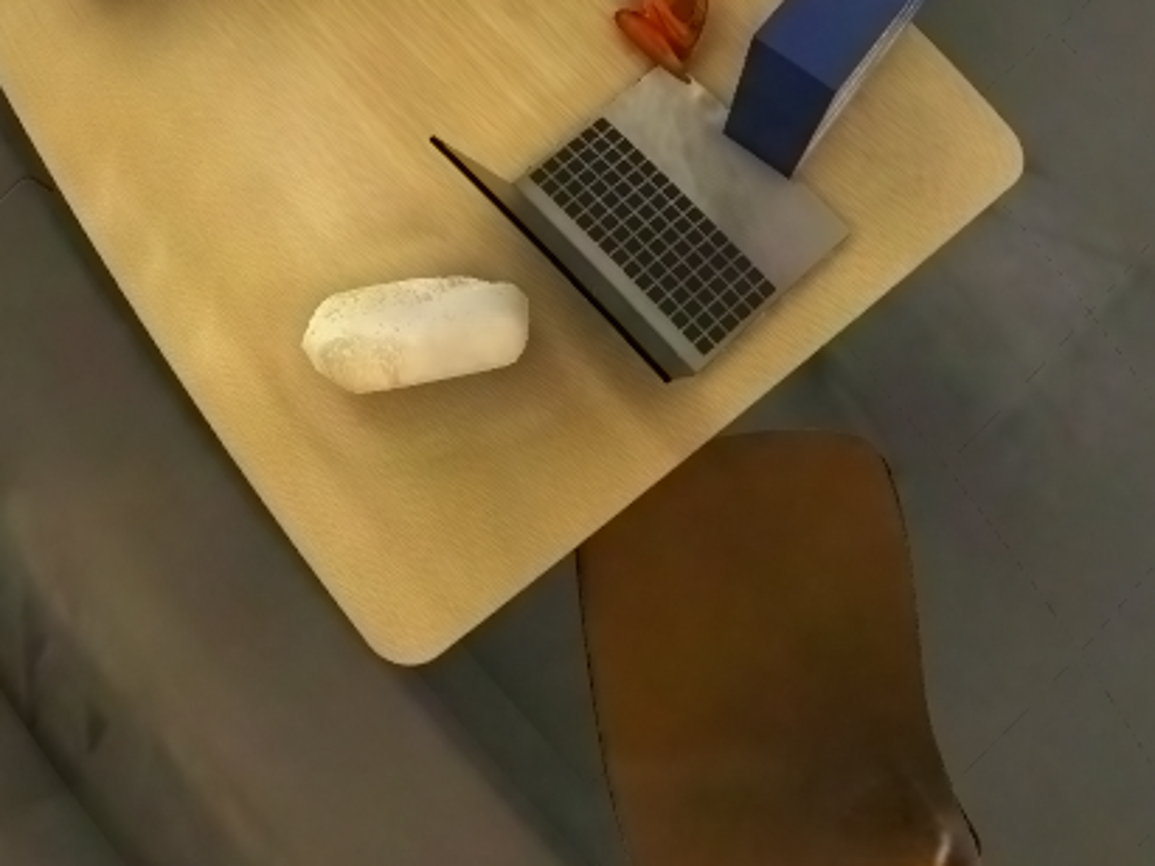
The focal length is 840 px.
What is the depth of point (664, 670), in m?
1.052
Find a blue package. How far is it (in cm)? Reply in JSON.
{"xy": [807, 82], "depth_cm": 62.0}
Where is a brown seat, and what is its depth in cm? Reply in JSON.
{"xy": [833, 746], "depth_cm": 100.7}
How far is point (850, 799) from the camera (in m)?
0.929
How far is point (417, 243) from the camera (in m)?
0.825
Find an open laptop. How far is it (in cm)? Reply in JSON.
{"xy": [614, 217], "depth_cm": 79.9}
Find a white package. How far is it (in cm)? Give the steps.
Position in the image: (389, 333)
Endpoints: (303, 350), (527, 313)
Size in pixels = sqrt((527 - 303)**2 + (350 - 313)**2) = 227 px
Physical size ~ 20.9 cm
Depth = focal length * physical size / size in pixels = 840 * 20.9 / 227 = 77.3 cm
